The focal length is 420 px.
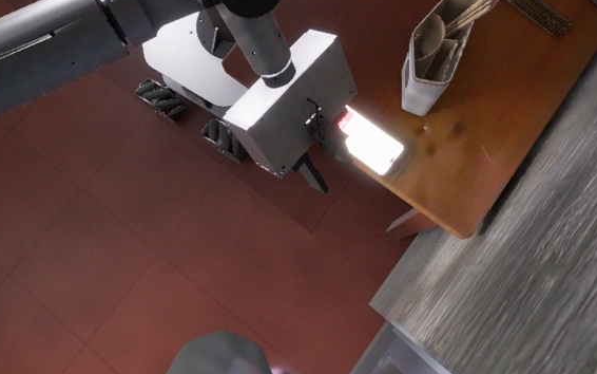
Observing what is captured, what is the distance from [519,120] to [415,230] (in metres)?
0.454

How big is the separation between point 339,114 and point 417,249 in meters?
0.912

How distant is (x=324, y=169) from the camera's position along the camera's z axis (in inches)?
61.89

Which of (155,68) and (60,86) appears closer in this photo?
(60,86)

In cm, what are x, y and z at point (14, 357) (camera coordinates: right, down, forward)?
(-101.3, 60.7, 151.4)

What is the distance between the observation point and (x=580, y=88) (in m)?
0.813

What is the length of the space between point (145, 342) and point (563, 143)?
142.0 centimetres

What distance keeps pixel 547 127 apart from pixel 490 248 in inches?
13.66

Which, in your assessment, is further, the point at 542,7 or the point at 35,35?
the point at 542,7

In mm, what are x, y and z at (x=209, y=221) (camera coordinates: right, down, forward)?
(-332, 128, 1562)

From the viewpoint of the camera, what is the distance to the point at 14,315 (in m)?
1.542

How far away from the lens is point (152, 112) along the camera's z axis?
166.1cm

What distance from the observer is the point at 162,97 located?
5.015 ft

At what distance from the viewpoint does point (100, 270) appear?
1553 millimetres

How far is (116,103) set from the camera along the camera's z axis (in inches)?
66.10

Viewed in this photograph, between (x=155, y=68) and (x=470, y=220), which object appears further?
(x=155, y=68)

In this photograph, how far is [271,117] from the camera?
416 mm

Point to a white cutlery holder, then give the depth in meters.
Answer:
(434,77), 0.798 meters
